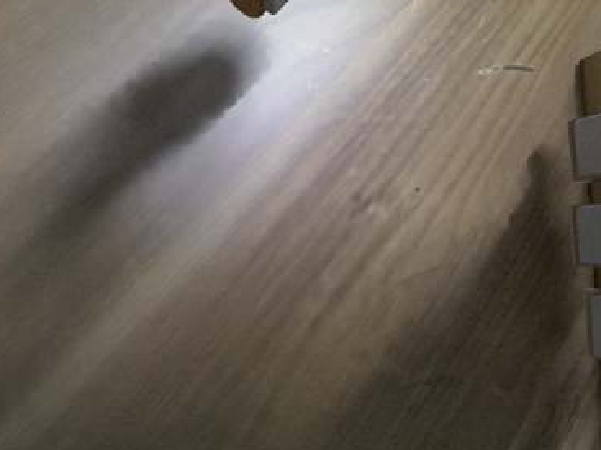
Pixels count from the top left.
| camera range to the point at column 480, row 48 (inches) | 7.4 |
| the point at column 374, row 61 or the point at column 95, row 76 in front | point at column 95, row 76 |
| nearer to lens (the point at column 49, row 208 / the point at column 264, row 113) | point at column 49, row 208 |
| estimated depth of the point at column 436, row 337 (inches) | 6.9 |
| the point at column 262, row 311 camera distance (inches) | 6.0 |
